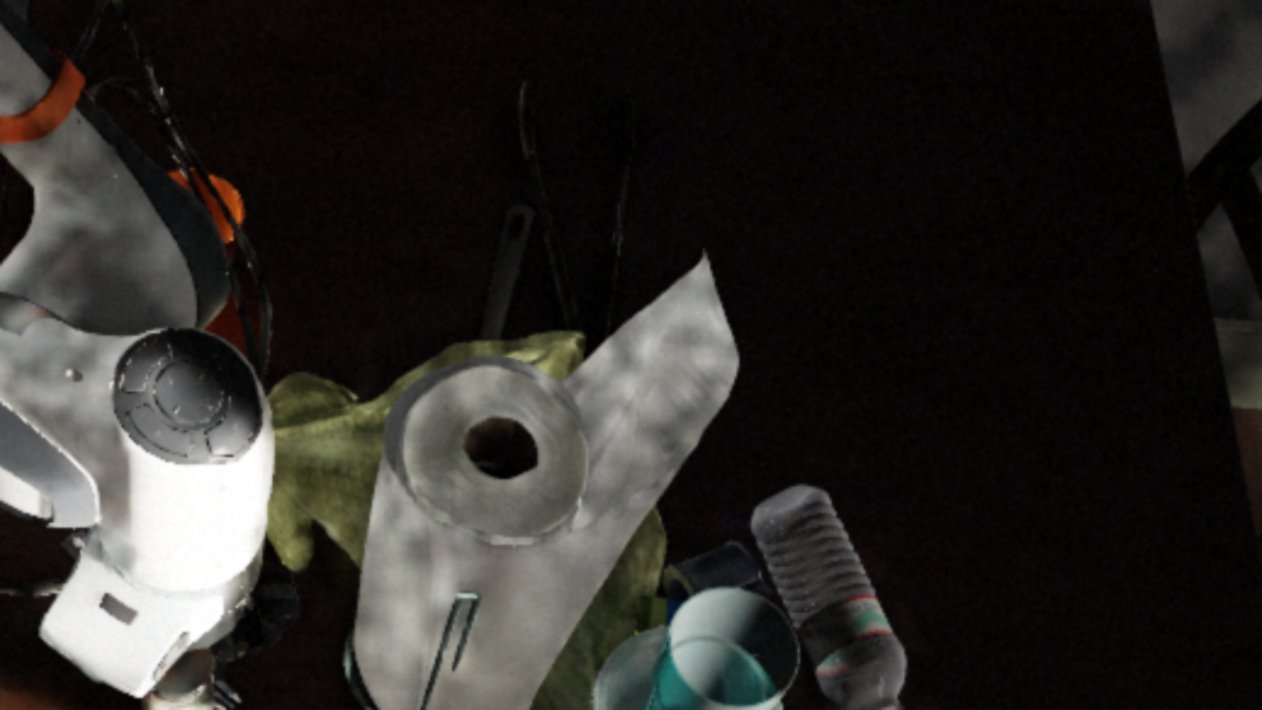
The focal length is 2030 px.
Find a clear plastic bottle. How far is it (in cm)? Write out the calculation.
Location: (801, 516)
Opposite edges: (782, 491), (880, 709)
Apparent size = √((880 - 782)² + (709 - 491)²) = 239 px
Actual size ≈ 17.5 cm
Distance from the camera = focal length × actual size / apparent size = 2030 × 17.5 / 239 = 148.6 cm
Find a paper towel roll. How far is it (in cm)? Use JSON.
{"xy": [613, 441], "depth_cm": 140.3}
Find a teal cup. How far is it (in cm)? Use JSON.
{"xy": [735, 635], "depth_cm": 136.7}
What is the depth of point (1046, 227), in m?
1.720
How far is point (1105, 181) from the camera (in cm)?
175.3
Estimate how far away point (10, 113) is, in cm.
94.7
